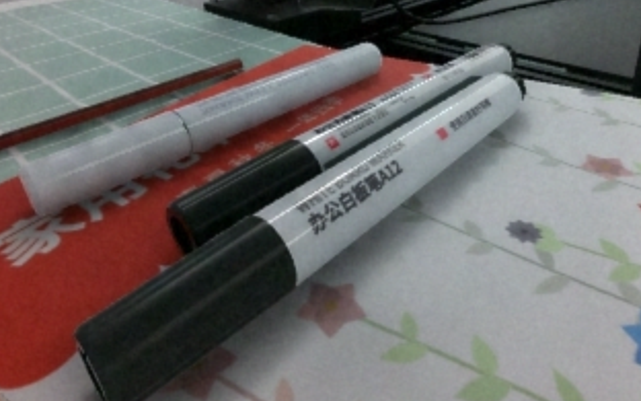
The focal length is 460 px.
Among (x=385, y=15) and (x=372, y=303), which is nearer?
(x=372, y=303)

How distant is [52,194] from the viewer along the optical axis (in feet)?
0.409

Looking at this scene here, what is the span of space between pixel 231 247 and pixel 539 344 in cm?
5.7

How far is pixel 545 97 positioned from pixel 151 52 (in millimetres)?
282

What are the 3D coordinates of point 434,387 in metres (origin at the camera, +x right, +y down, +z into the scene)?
(0.019, 0.028, 0.083)

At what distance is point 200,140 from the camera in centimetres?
14.5

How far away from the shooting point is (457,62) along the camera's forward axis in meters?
0.153

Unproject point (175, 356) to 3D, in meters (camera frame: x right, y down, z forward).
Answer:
(-0.021, 0.022, 0.083)

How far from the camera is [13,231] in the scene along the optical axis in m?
0.128

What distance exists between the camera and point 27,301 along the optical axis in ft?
0.356

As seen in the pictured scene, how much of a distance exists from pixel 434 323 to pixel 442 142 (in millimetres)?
48

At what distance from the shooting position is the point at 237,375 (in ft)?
0.293

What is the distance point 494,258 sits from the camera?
10.2 cm

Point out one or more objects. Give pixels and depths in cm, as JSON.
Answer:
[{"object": "white marker", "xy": [311, 225], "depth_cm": 9.6}]

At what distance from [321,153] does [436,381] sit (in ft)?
0.184

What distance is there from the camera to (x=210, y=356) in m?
0.093
